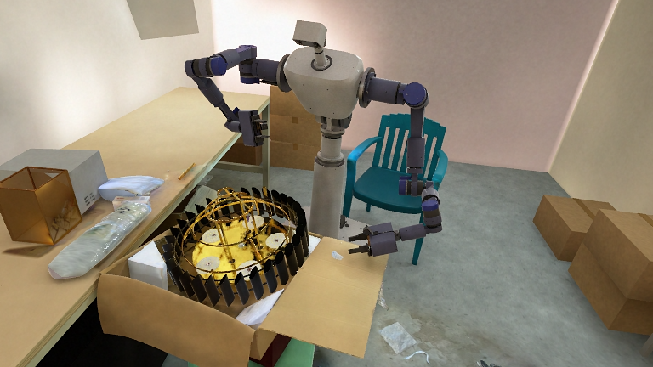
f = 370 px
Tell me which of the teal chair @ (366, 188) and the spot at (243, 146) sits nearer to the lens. teal chair @ (366, 188)
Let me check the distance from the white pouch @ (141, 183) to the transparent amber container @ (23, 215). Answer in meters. 0.39
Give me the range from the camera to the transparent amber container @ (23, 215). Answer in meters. 1.13
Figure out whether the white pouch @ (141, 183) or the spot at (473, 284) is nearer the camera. white pouch @ (141, 183)
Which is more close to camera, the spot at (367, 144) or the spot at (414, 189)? spot at (414, 189)
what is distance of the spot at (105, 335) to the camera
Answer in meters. 1.29
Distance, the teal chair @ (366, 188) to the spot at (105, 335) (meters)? 1.64
